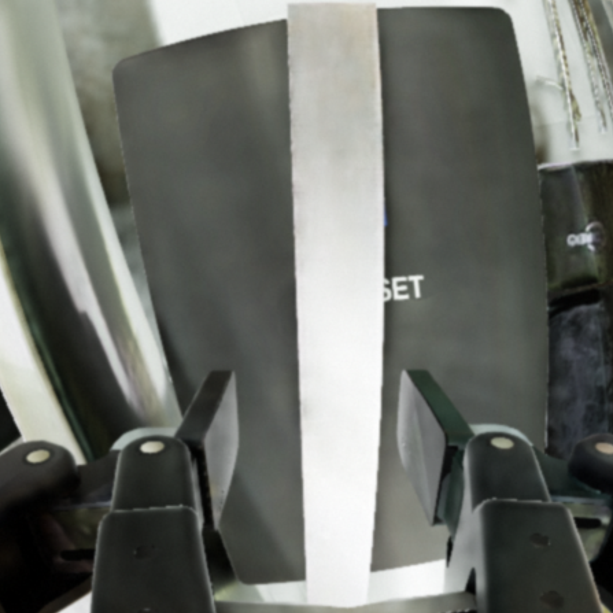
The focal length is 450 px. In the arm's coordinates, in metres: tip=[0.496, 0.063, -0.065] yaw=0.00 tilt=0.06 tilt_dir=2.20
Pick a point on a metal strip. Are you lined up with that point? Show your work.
Metal strip: at (353, 292)
Spot straight below the gripper: (318, 380)
Error right in the image ≈ 0.009 m
Error up in the image ≈ 0.027 m
Image right, in the arm's axes = (cos(yaw), sin(yaw)) = (cos(0.00), sin(0.00)) = (1.000, 0.000)
Image up, in the arm's axes = (-sin(yaw), cos(yaw)) = (0.000, 1.000)
Move = error right × image right + error up × image up = 0.009 × (1.000, 0.000) + 0.027 × (0.000, 1.000) = (0.009, 0.027) m
New position = tip + move = (0.496, 0.063) + (0.009, 0.027) = (0.505, 0.090) m
Distance to move = √(0.009² + 0.027²) = 0.028 m
Lined up (within 0.02 m)? 0.028 ≥ 0.02, so no
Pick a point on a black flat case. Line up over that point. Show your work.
Black flat case: at (185, 95)
Spot straight below the gripper: (318, 380)
Error right in the image ≈ -0.039 m
Error up in the image ≈ 0.085 m
Image right, in the arm's axes = (cos(yaw), sin(yaw)) = (cos(0.00), sin(0.00)) = (1.000, 0.000)
Image up, in the arm's axes = (-sin(yaw), cos(yaw)) = (0.000, 1.000)
Move = error right × image right + error up × image up = -0.039 × (1.000, 0.000) + 0.085 × (0.000, 1.000) = (-0.039, 0.085) m
New position = tip + move = (0.496, 0.063) + (-0.039, 0.085) = (0.457, 0.148) m
Distance to move = √((-0.039)² + 0.085²) = 0.094 m
Lined up before moving (within 0.02 m)? 0.094 ≥ 0.02, so no
